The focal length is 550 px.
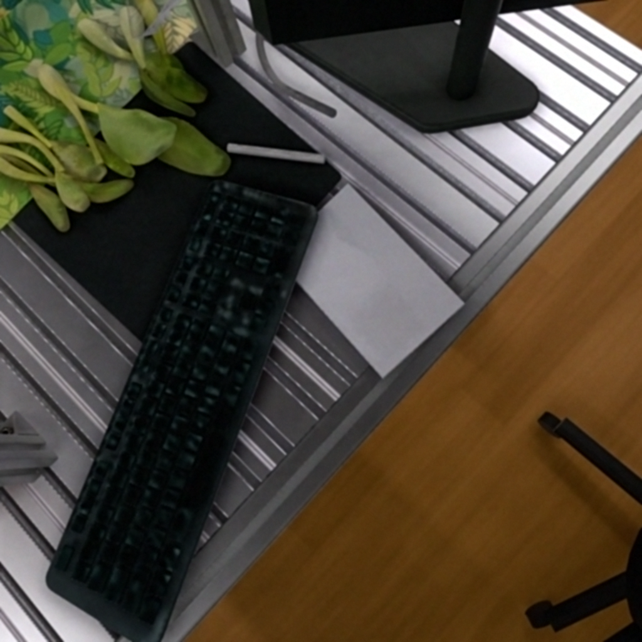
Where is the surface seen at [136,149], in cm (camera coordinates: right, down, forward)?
(-17.4, -16.1, 51.5)

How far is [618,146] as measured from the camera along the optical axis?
50.0 cm

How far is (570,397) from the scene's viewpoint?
3.848ft

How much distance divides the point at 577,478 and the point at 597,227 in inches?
22.15

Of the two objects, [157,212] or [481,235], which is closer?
[481,235]

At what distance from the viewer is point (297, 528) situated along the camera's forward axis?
1164 millimetres

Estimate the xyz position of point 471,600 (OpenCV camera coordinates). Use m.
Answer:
(0.302, 0.563, 1.102)

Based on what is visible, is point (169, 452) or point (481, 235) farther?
point (481, 235)

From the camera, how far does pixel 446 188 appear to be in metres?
0.507

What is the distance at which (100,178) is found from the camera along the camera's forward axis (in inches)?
21.11

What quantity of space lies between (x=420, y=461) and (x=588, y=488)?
34.3 centimetres

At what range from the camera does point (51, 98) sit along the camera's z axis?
56.7 centimetres

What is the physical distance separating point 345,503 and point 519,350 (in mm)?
505

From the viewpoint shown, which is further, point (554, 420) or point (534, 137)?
point (554, 420)

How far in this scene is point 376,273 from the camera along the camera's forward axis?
0.481 metres

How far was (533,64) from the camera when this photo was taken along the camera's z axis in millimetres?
527

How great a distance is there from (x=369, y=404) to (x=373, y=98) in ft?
0.948
